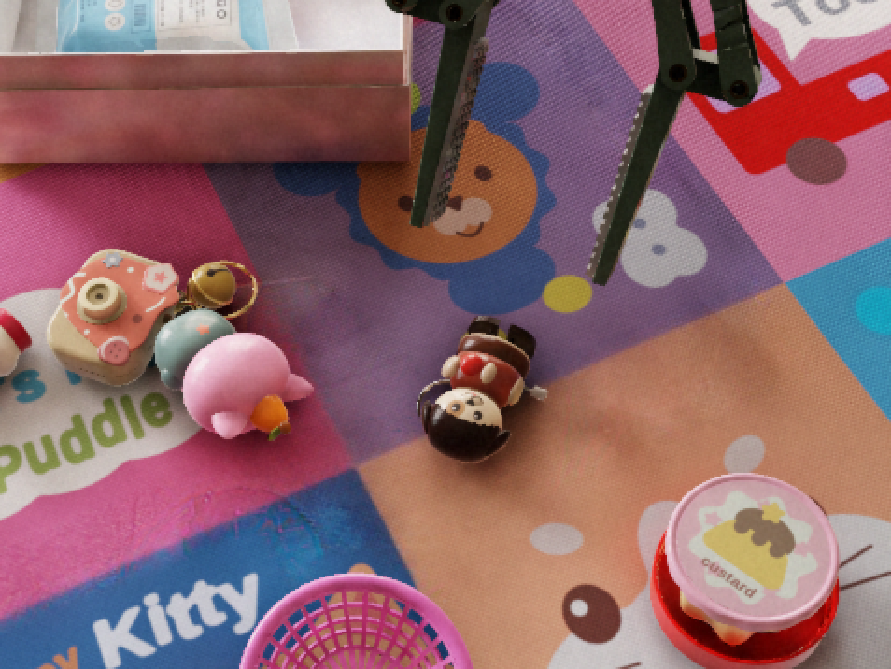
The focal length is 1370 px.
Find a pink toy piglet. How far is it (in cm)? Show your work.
Pixel: (232, 385)
Edge pixels: (202, 426), (250, 334)
Size in pixels = sqrt((250 - 202)**2 + (426 - 334)**2) = 104 px
Actual size ~ 4.1 cm
Distance from the camera = focal length * actual size / size in pixels = 1370 * 4.1 / 104 = 54.0 cm
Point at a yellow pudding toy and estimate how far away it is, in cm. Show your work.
Pixel: (733, 524)
Edge pixels: (673, 579), (830, 526)
Size in pixels = sqrt((830 - 673)**2 + (579 - 526)**2) = 166 px
Actual size ~ 5.8 cm
Distance from the camera = focal length * actual size / size in pixels = 1370 * 5.8 / 166 = 47.9 cm
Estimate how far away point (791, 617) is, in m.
0.456
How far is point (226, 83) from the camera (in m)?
0.586
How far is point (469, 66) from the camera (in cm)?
47.5
